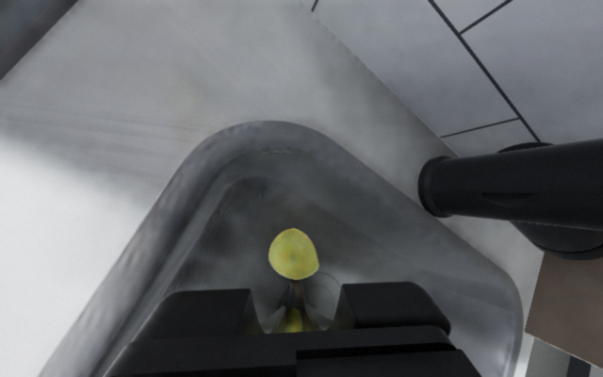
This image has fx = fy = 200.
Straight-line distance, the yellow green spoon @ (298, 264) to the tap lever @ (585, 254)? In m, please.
About 0.131m apart.
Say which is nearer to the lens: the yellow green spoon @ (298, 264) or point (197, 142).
Point (197, 142) is closest.
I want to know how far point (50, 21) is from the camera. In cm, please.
It's 5.8cm away.
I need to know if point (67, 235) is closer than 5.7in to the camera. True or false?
true
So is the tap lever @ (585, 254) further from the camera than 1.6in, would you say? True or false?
true
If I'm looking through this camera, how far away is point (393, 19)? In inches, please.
Its depth is about 3.1in.
